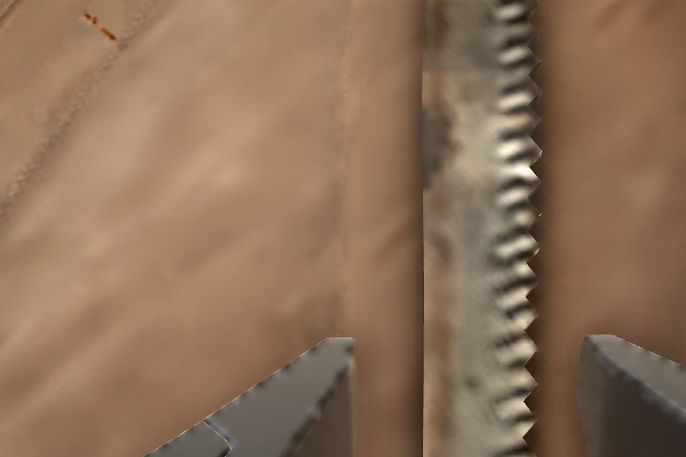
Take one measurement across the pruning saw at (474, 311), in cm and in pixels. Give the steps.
True size ≈ 1.7 cm
Edge pixels: (424, 311), (536, 311)
Apparent size = 536 - 424 = 112 px
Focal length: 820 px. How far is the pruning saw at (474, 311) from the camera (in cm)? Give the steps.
Depth = focal length · true size / apparent size = 820 · 1.7 / 112 = 12.4 cm
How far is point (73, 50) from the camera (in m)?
0.159
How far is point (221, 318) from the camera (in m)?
0.140
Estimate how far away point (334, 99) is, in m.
0.149
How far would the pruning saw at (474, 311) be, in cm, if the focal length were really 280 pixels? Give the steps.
Depth = focal length · true size / apparent size = 280 · 1.7 / 112 = 4.2 cm
